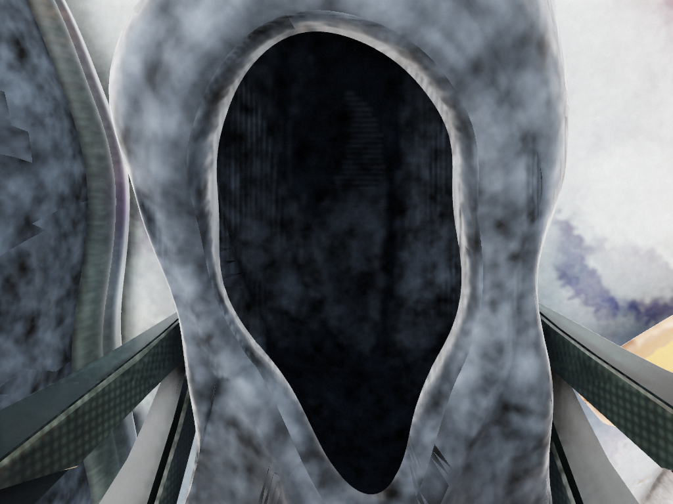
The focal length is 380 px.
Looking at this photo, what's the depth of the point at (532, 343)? about 68 millimeters
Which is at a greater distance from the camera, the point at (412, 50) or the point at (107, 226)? the point at (107, 226)
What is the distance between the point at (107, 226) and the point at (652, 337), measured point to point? about 203 millimeters
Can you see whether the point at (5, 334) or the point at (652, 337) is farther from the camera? the point at (652, 337)
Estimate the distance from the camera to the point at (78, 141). about 122 millimeters
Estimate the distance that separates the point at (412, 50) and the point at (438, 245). about 81 millimeters
